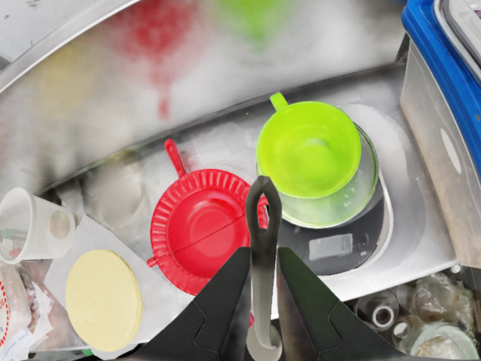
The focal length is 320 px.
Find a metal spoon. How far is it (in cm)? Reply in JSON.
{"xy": [262, 267], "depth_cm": 10.6}
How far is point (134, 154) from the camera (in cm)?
48.0
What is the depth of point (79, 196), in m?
0.493
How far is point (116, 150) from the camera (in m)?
0.458
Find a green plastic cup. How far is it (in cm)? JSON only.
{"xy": [292, 144], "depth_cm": 37.6}
